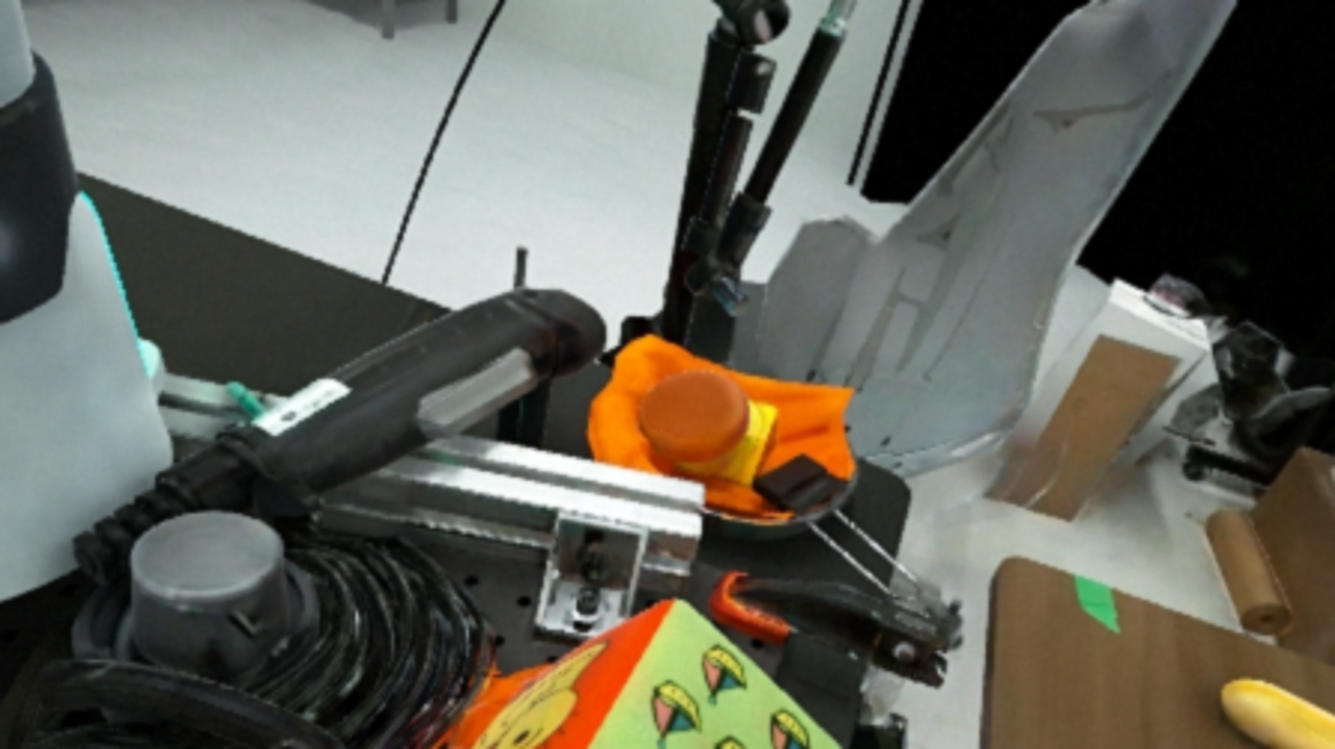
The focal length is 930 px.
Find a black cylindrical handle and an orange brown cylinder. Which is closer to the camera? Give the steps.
Black cylindrical handle: pixel (341, 413), depth: about 35.7 cm
Orange brown cylinder: pixel (679, 422), depth: about 48.3 cm
Depths: 35.7 < 48.3
Closer to the camera: black cylindrical handle
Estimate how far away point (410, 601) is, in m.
0.344
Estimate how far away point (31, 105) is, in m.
0.252
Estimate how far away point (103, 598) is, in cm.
29.8
